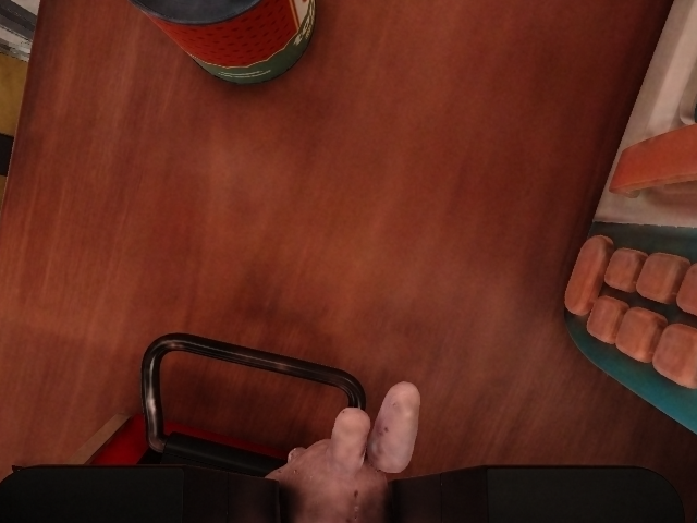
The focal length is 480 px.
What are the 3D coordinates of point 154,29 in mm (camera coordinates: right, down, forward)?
(-94, -112, 227)

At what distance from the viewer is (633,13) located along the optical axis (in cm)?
23.0

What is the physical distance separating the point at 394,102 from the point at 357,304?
10.2cm

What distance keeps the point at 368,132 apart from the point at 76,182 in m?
0.149

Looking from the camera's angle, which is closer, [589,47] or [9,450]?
[589,47]

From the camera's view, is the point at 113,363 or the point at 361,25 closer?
the point at 361,25

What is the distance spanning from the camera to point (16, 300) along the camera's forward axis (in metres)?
0.244

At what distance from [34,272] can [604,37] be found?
307mm

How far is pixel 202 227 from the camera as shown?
240 mm

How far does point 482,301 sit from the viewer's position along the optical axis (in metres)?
0.248

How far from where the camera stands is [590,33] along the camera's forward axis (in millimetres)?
231

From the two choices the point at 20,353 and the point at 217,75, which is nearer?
the point at 217,75

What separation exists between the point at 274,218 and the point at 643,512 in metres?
0.196

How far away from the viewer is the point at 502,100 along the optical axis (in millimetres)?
234

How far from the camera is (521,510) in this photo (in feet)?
0.232

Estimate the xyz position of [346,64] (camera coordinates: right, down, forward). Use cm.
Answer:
(-0.1, -9.5, 23.1)

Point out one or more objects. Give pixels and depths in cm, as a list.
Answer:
- drawer (227, 453): 20.9 cm
- pink toy (319, 474): 11.7 cm

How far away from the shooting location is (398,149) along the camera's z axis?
237 mm
